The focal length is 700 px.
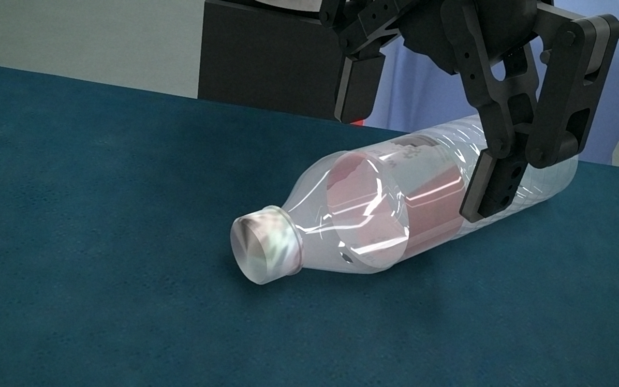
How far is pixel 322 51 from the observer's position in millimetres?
638

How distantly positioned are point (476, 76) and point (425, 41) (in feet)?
0.118

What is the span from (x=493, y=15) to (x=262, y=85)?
40.4 cm

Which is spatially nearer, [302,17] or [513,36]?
[513,36]

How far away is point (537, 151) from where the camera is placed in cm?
27.7

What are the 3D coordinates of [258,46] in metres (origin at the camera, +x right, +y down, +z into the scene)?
(-0.047, -0.134, 0.642)

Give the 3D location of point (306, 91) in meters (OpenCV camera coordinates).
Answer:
(-0.003, -0.096, 0.663)

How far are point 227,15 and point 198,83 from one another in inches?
3.02

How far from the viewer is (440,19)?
30.1cm

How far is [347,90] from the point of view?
362 mm

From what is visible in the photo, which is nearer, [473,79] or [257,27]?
[473,79]

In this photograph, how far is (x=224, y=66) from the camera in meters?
0.657

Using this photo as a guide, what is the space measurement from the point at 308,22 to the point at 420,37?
325 mm

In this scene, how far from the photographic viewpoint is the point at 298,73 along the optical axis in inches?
25.71

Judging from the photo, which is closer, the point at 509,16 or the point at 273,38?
the point at 509,16

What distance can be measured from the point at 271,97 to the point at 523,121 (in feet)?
1.291

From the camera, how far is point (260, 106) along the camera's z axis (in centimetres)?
67.8

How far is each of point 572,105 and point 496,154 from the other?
0.040m

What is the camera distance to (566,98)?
263mm

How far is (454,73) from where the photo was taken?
307 mm

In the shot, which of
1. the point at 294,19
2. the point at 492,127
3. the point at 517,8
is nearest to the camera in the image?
the point at 517,8

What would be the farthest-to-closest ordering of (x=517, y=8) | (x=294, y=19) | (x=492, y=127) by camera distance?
(x=294, y=19) → (x=492, y=127) → (x=517, y=8)

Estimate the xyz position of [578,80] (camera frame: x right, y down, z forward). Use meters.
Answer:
(0.100, -0.042, 0.260)
